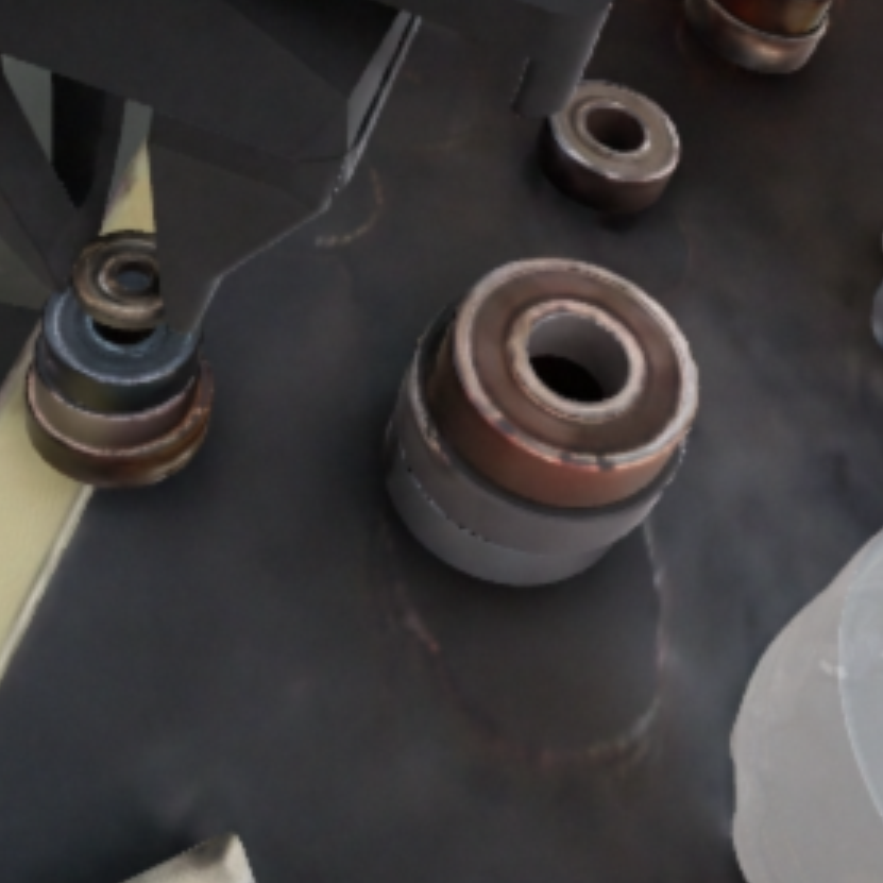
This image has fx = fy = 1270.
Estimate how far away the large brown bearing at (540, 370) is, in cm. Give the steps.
True size ~ 4.4 cm
Endpoints: (449, 325), (678, 439)
Size in pixels = sqrt((678 - 449)**2 + (439 - 325)**2) = 256 px
Distance from the camera = focal length * true size / size in pixels = 1270 * 4.4 / 256 = 21.8 cm
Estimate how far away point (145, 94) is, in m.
0.127
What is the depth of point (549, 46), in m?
0.117
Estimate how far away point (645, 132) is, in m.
0.312
